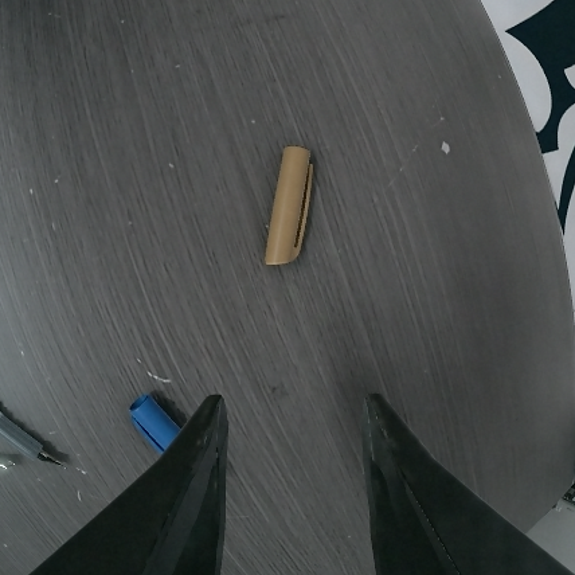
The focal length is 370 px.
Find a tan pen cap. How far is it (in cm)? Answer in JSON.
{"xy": [285, 218], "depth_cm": 17.2}
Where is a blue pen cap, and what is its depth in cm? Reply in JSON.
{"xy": [145, 422], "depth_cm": 15.0}
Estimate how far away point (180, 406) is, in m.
0.168
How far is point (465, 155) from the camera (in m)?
0.225
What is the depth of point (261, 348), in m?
0.181
